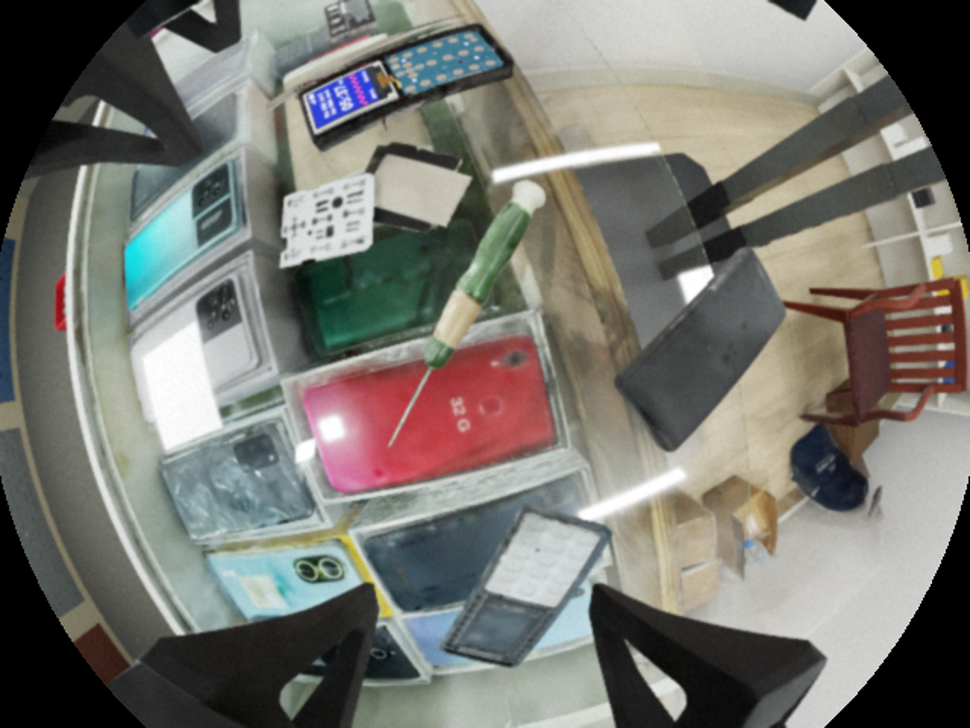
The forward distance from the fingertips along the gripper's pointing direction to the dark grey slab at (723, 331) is 4.9 cm.
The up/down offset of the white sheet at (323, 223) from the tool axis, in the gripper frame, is 14.3 cm up.
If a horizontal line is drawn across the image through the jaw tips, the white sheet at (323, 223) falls above it.
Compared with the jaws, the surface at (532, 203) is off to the right.
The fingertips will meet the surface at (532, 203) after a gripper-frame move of 2.1 cm right, 14.5 cm up and 4.6 cm forward.
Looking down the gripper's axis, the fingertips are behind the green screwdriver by 4.2 cm.
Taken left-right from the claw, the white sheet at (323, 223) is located 7.6 cm left.
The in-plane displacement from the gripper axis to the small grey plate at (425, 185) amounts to 2.7 cm left and 15.8 cm up.
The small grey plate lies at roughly 14.0 cm from the camera.
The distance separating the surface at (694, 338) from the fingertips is 14.0 cm.
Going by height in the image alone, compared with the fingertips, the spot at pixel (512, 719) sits lower.
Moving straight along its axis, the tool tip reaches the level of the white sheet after 5.2 cm.
